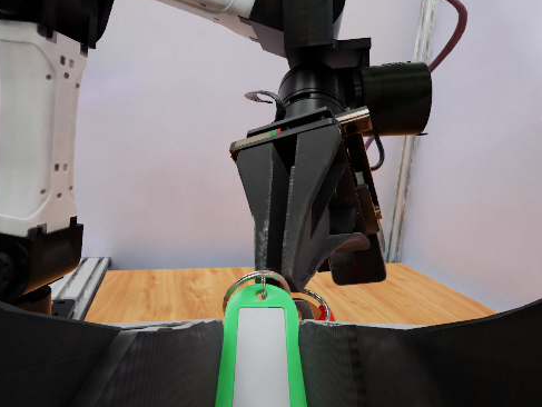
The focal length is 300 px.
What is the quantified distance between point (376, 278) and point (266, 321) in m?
0.171

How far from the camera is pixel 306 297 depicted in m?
0.568

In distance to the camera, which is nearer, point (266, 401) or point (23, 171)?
point (266, 401)

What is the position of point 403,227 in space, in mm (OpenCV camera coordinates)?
(366, 63, 857)

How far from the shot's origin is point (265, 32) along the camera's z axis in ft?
0.772

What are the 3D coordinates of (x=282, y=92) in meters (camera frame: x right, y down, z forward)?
(0.009, -0.091, 0.244)

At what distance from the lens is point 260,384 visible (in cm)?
7.7

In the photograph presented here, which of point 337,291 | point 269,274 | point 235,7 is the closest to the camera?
point 269,274

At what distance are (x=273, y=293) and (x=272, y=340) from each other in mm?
15

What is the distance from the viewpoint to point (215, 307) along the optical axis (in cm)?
49.7

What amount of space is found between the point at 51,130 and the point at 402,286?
0.671m

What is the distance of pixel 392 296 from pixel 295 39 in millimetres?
545

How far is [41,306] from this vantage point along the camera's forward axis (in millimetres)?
326

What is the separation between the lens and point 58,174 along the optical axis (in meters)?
0.295

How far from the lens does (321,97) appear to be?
8.42 inches

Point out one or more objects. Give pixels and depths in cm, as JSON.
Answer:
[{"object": "keyring", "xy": [237, 285], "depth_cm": 9.5}]

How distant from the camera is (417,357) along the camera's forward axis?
0.089 ft

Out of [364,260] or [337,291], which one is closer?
[364,260]
